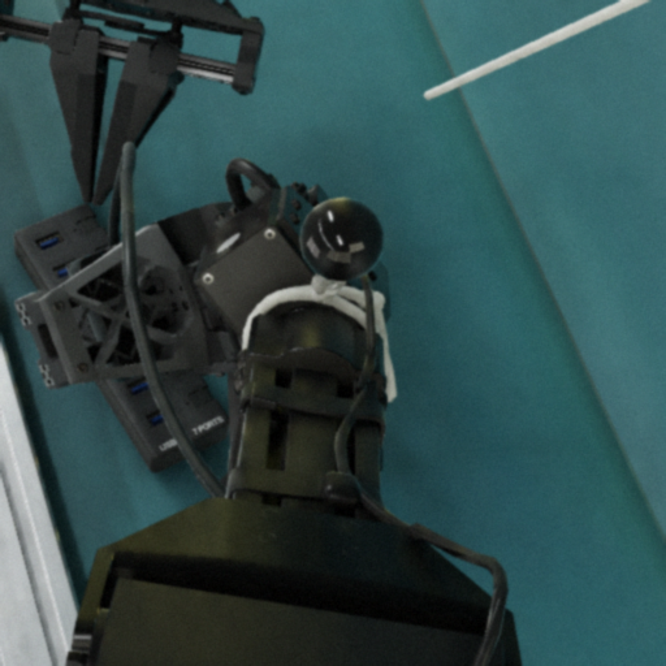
Question: Is the point at (654, 51) nearer the camera than the black usb cable at (129, 160), or is it the reverse?
a. the black usb cable at (129, 160) b. the point at (654, 51)
Answer: a

Question: Work out how far the point at (50, 379) is from the camera's viewpoint.
a. 70.2cm b. 46.4cm c. 106.1cm d. 30.7cm
Answer: a

Question: Report the depth value at the point at (544, 359).
a. 88.7cm b. 179.3cm c. 362.6cm
Answer: a

Question: What's the depth to the point at (535, 94)?
a. 196.5cm b. 421.3cm c. 91.6cm
Answer: c

Question: Less than 40cm between the lens and the point at (33, 164)?
a. No b. Yes
Answer: a

